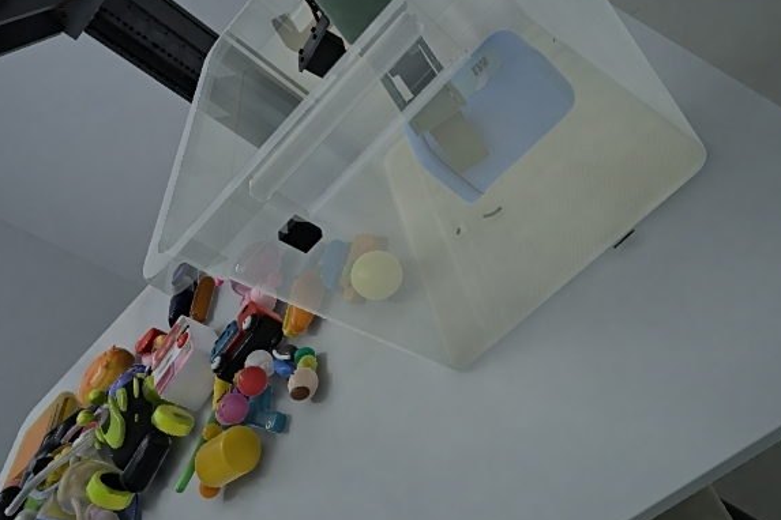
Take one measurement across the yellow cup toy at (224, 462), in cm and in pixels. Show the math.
Physical size ≈ 5.9 cm
Edges: (195, 460), (256, 465)
Apparent size = sqrt((256 - 195)^2 + (465 - 460)^2) = 61 px
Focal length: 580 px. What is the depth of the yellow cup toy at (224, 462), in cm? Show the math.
Depth = focal length * physical size / apparent size = 580 * 5.9 / 61 = 56.1 cm
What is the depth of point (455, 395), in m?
0.413
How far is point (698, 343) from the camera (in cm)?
30.9
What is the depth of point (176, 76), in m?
1.286
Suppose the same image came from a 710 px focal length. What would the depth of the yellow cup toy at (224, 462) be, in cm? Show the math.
Depth = focal length * physical size / apparent size = 710 * 5.9 / 61 = 68.7 cm
